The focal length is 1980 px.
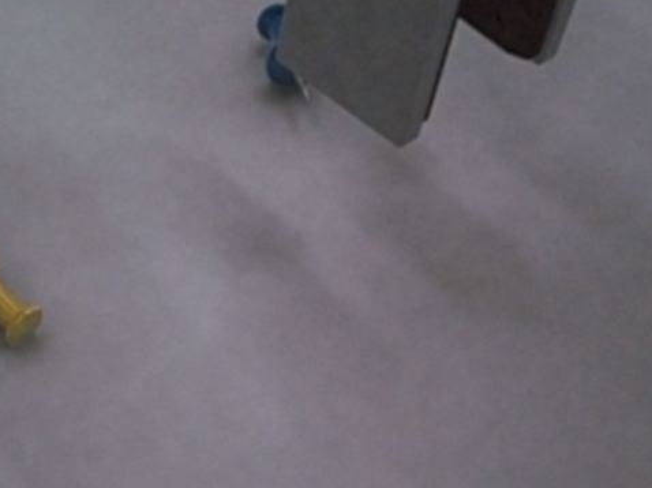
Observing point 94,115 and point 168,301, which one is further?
point 94,115

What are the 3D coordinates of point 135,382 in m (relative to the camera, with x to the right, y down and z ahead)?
(-0.025, 0.018, 0.259)

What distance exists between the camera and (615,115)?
0.322 metres

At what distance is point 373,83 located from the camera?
0.264 m

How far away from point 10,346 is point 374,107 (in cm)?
5.8

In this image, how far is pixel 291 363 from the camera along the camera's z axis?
0.875ft

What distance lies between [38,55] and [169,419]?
3.00 inches

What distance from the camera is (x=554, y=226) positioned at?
11.74 inches

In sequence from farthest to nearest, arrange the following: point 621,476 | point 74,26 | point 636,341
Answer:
point 74,26, point 636,341, point 621,476

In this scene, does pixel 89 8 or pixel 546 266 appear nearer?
pixel 546 266

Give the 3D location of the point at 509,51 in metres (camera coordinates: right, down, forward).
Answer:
(0.026, -0.028, 0.287)

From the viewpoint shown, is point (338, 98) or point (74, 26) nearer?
point (338, 98)

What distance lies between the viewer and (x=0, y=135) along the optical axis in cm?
29.0

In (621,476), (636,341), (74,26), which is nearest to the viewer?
(621,476)

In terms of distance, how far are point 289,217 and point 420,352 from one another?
3.1 cm

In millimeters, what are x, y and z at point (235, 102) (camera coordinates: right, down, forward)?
(-14, -22, 306)

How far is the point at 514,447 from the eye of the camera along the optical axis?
26.3 cm

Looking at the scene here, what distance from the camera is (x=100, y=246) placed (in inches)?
10.89

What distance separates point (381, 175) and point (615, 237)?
0.036 m

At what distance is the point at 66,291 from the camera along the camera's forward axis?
0.269 m

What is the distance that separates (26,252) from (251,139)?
44 millimetres

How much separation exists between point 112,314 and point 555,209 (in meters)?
0.074

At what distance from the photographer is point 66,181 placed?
0.936 ft
